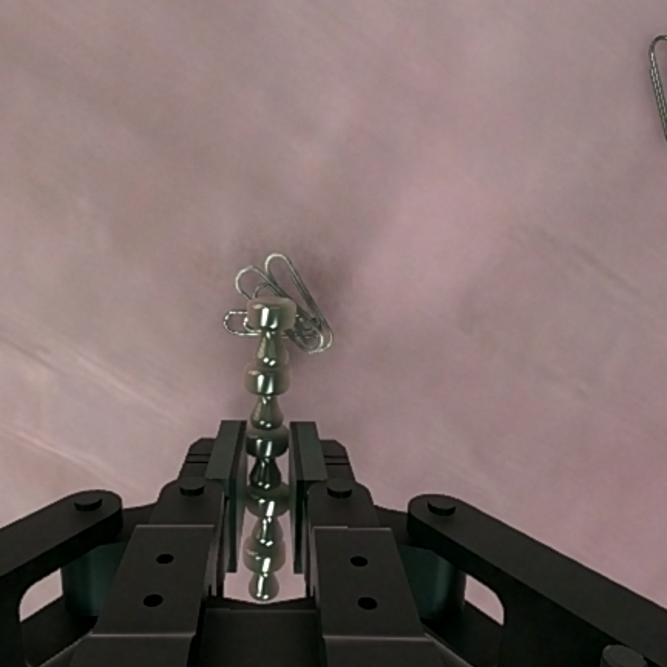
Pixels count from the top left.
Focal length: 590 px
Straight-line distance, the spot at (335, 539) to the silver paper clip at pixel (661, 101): 15.2 centimeters.
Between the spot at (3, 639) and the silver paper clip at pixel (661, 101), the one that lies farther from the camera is the silver paper clip at pixel (661, 101).
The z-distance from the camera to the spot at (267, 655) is 7.2 centimeters.
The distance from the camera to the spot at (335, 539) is 8.8 centimeters.
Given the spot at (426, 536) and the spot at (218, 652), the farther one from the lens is the spot at (426, 536).
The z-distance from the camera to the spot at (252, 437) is 14.5 centimeters.
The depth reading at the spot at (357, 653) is 6.2 centimeters.
